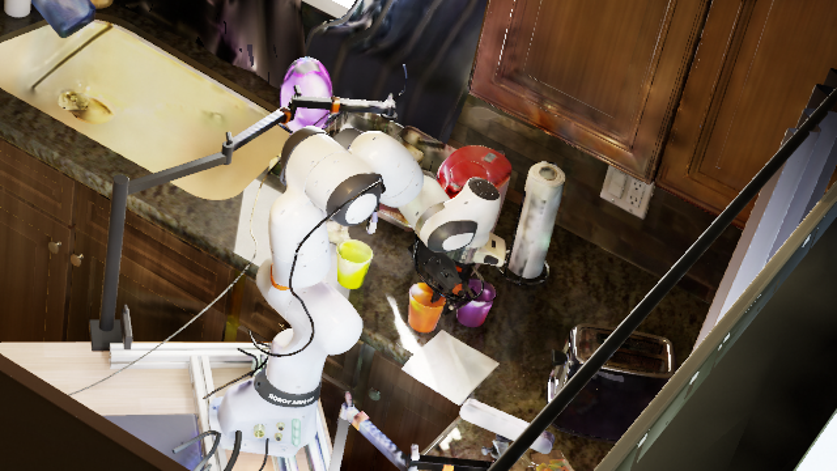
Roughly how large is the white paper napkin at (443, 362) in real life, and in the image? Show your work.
True size ≈ 15.3 cm
Endpoints: (419, 348), (479, 384)
Size in the image = √((479 - 419)² + (384 - 348)²) = 70 px
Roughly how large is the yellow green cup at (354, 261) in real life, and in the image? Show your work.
True size ≈ 10.8 cm
Endpoints: (354, 239), (354, 289)
Size in the image = 289 - 239 = 50 px
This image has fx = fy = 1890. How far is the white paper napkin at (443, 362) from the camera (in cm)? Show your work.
Distance = focal length × true size / size in the image = 1890 × 15.3 / 70 = 413.1 cm
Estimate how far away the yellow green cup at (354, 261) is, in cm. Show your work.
Distance = focal length × true size / size in the image = 1890 × 10.8 / 50 = 408.2 cm
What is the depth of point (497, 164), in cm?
414.0
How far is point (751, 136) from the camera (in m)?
3.583
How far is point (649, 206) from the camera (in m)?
4.278
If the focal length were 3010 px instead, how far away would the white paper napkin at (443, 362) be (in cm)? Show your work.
Distance = focal length × true size / size in the image = 3010 × 15.3 / 70 = 657.9 cm
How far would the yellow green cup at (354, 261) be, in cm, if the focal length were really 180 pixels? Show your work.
Distance = focal length × true size / size in the image = 180 × 10.8 / 50 = 38.9 cm
